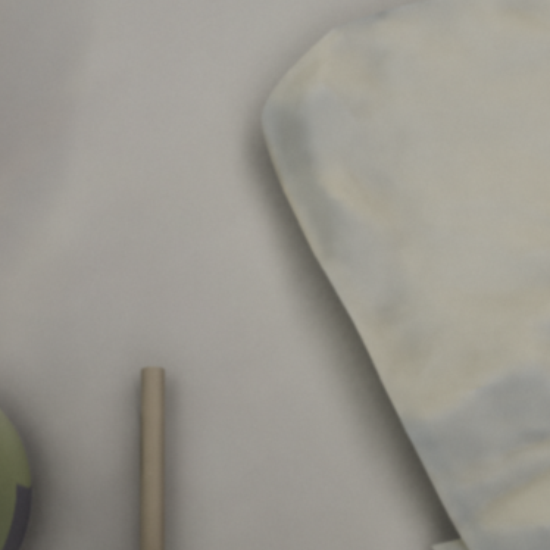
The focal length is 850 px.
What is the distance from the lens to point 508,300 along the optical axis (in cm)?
15.9

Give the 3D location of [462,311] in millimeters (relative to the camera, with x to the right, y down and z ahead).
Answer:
(34, 7, 160)

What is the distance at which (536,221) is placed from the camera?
163 mm

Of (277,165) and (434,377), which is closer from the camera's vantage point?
(434,377)

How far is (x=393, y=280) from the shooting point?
0.165m

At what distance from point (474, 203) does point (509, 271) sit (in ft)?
0.048

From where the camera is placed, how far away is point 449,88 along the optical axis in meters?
0.173

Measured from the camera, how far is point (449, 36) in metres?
0.178

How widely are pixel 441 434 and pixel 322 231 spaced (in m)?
0.045

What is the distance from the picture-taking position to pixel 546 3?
0.588 ft

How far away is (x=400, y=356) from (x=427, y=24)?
69 mm

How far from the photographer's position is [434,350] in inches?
6.23

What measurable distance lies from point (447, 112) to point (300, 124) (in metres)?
0.029

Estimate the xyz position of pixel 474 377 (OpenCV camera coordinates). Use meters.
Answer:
(0.035, 0.018, 0.154)

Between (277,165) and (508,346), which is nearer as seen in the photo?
(508,346)

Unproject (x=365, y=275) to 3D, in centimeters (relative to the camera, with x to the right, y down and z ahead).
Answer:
(1.7, 0.0, 16.5)

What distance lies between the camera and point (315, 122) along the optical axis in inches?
6.72

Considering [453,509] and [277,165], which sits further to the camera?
[277,165]

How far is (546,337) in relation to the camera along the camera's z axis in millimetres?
154

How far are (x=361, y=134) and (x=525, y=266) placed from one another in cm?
4.1

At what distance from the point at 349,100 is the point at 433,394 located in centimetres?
6.0
